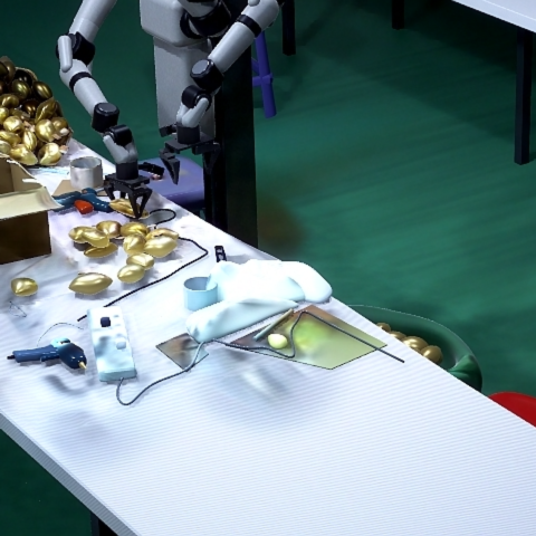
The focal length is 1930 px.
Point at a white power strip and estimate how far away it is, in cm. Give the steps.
Pixel: (114, 341)
Edge pixels: (92, 347), (129, 340)
Size in pixels = sqrt((129 - 92)**2 + (347 - 340)**2) = 38 px
Real size ~ 8.2 cm
Distance from the camera = focal length * real size / size in pixels = 1930 * 8.2 / 38 = 416.5 cm
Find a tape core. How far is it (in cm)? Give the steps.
Pixel: (199, 300)
Edge pixels: (183, 293), (217, 293)
Size in pixels = 217 - 183 = 34 px
Real size ~ 7.9 cm
Distance from the camera = focal length * real size / size in pixels = 1930 * 7.9 / 34 = 448.4 cm
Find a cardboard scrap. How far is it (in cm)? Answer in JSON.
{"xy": [184, 342], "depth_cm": 427.6}
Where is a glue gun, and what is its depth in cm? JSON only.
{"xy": [73, 361], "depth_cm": 415.1}
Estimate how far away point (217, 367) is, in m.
4.173
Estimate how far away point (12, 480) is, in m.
5.141
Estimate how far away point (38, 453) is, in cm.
389.6
